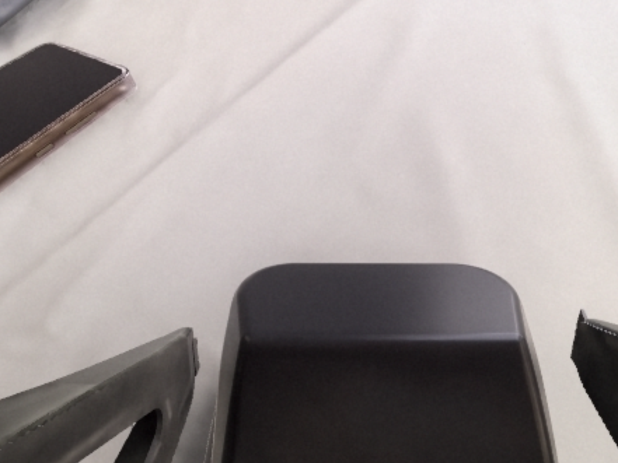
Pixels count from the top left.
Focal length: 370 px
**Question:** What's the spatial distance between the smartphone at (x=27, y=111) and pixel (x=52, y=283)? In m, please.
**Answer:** Approx. 0.113 m.

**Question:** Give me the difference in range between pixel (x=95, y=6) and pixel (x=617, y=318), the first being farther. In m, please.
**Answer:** Approx. 0.169 m.

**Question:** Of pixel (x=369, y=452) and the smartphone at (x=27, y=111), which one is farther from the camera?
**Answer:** The smartphone at (x=27, y=111).

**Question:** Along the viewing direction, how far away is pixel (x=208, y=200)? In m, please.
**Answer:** Approx. 0.198 m.

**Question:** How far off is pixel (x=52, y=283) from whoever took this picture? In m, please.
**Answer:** Approx. 0.180 m.

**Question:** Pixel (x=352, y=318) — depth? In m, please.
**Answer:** Approx. 0.093 m.

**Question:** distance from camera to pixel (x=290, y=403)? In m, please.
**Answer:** Approx. 0.083 m.

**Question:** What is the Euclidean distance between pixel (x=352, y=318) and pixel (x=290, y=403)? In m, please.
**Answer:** Approx. 0.023 m.

